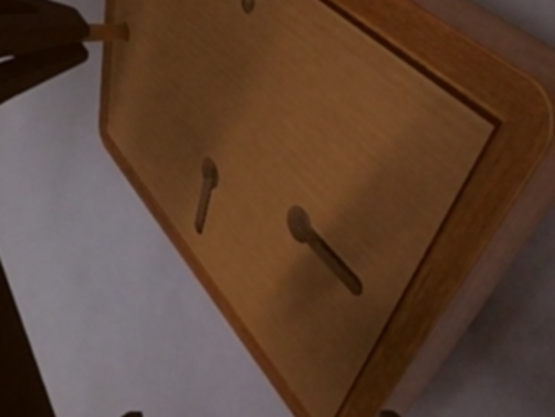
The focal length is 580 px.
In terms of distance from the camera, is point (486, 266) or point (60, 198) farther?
point (60, 198)

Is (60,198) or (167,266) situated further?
(60,198)

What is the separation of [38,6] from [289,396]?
0.145 m

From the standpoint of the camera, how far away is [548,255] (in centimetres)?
11.9

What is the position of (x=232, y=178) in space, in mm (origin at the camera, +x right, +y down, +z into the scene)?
(-13, -9, 171)

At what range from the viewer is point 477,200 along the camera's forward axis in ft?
0.346

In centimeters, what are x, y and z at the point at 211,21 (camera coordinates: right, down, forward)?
(-1.8, -5.2, 16.2)

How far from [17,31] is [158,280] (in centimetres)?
14.9

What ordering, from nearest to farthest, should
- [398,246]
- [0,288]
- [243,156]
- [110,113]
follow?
[398,246]
[243,156]
[110,113]
[0,288]

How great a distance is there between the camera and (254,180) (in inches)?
6.36

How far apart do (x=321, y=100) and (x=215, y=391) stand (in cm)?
17.3

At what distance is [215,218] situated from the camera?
7.26 inches

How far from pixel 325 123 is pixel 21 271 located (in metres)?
0.503

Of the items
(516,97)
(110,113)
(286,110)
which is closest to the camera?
(516,97)

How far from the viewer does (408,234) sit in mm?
120

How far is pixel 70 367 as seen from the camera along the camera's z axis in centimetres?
48.2

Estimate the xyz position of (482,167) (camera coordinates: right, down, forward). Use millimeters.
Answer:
(36, -7, 103)

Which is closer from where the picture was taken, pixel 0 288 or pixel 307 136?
pixel 307 136

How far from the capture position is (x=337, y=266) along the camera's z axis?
5.69 inches

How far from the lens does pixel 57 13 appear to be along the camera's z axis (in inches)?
7.40

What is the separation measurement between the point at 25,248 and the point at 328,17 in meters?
0.467

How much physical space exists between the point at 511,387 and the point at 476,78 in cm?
7.4

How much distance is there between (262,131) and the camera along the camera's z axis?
15.3 cm
